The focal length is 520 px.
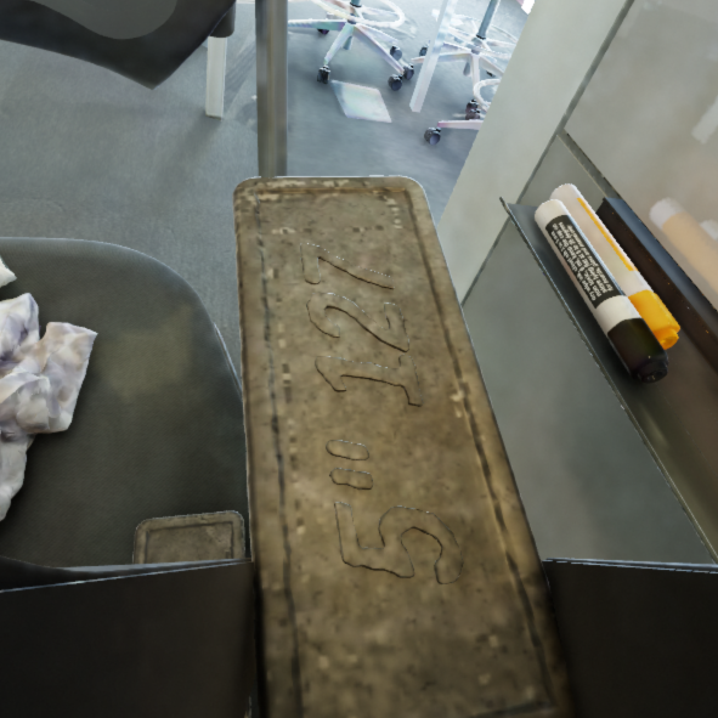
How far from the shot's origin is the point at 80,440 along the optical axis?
0.995 feet

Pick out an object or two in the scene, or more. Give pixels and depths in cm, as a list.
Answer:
- eraser [377,351]: 11.2 cm
- black-labelled marker [572,248]: 26.8 cm

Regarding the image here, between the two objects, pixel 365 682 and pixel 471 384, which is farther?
pixel 471 384

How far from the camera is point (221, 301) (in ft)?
4.672

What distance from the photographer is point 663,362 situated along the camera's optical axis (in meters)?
0.224

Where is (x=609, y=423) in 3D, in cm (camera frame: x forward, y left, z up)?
(32.9, -15.7, -4.0)

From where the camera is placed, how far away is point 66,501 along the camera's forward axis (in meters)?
0.281

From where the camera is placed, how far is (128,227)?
4.983 ft

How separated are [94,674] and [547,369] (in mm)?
382

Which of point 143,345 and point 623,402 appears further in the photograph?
point 143,345

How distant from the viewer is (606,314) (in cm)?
24.3

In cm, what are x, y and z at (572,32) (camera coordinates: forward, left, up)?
(36.5, -15.0, 23.0)

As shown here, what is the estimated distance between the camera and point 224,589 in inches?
2.76

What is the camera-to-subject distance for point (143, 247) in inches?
58.42

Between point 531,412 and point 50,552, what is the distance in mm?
324

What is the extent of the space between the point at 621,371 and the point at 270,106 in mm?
234

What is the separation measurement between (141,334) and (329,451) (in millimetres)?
297

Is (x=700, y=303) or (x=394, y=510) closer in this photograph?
(x=394, y=510)
